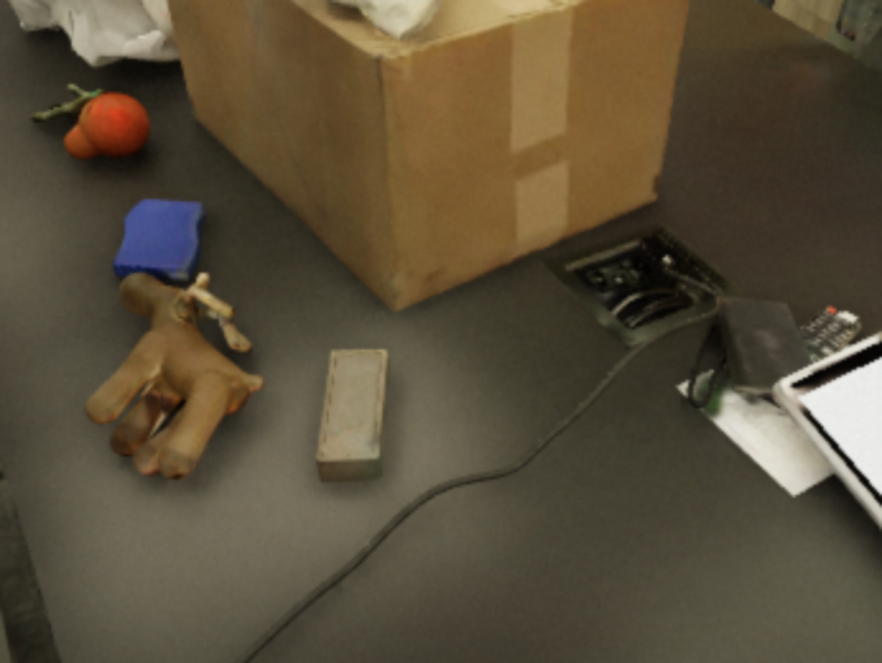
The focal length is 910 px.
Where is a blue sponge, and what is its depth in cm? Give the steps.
Location: (149, 233)
Edge pixels: (125, 237), (201, 242)
Size in the image = √((201 - 125)² + (242 - 237)²) = 76 px
True size ≈ 7.4 cm
Depth = focal length × true size / size in the image = 910 × 7.4 / 76 = 88.6 cm
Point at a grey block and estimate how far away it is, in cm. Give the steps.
Location: (368, 404)
Edge pixels: (321, 413), (384, 417)
Size in the image = √((384 - 321)² + (417 - 413)²) = 63 px
True size ≈ 5.3 cm
Depth = focal length × true size / size in the image = 910 × 5.3 / 63 = 76.6 cm
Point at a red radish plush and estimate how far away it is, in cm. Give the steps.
Location: (103, 133)
Edge pixels: (84, 160), (95, 92)
Size in the image = √((95 - 84)² + (160 - 92)²) = 69 px
True size ≈ 7.7 cm
Depth = focal length × true size / size in the image = 910 × 7.7 / 69 = 101.6 cm
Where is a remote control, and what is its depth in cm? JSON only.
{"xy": [834, 322], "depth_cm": 90.2}
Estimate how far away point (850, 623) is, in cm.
68.5
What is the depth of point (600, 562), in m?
0.71
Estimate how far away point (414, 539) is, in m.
0.71
